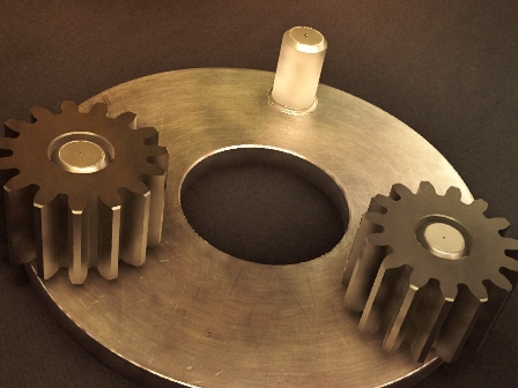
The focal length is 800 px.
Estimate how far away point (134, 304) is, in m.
0.199
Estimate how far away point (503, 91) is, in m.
0.326
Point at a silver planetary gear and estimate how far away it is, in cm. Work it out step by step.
Pixel: (423, 300)
Edges: (388, 351), (463, 202)
Span in pixels = sqrt((463 - 388)^2 + (351 - 202)^2) = 167 px
Physical span ≈ 4.4 cm
Depth = focal length * physical span / span in pixels = 800 * 4.4 / 167 = 21.1 cm
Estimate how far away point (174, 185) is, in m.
0.233
